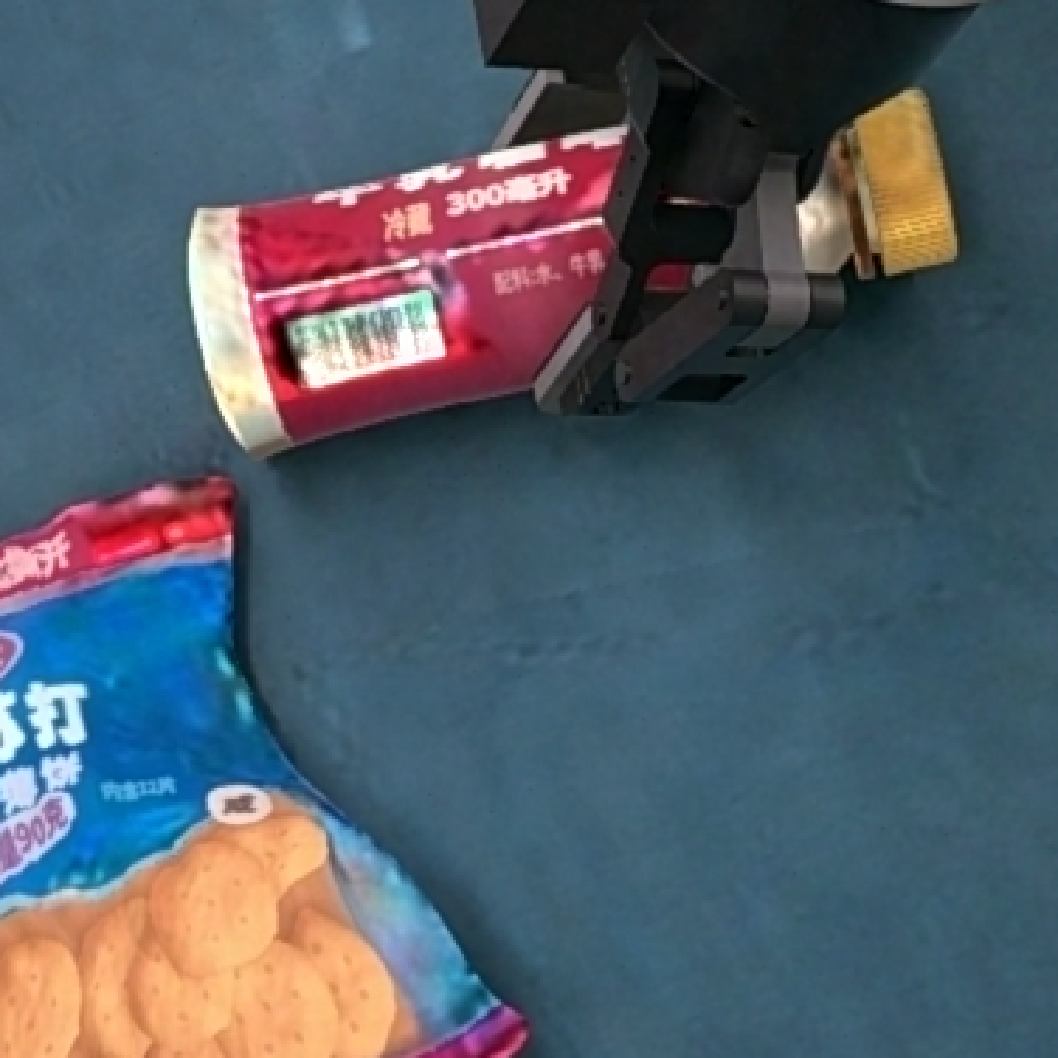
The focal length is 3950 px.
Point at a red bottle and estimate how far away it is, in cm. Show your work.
Location: (279, 361)
Endpoints: (402, 174), (448, 404)
Apparent size = √((448 - 402)² + (404 - 174)²) = 235 px
Physical size ≈ 5.1 cm
Depth = focal length × physical size / apparent size = 3950 × 5.1 / 235 = 85.7 cm
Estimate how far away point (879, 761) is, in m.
0.857
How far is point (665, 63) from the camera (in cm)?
79.1
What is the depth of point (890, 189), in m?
0.853
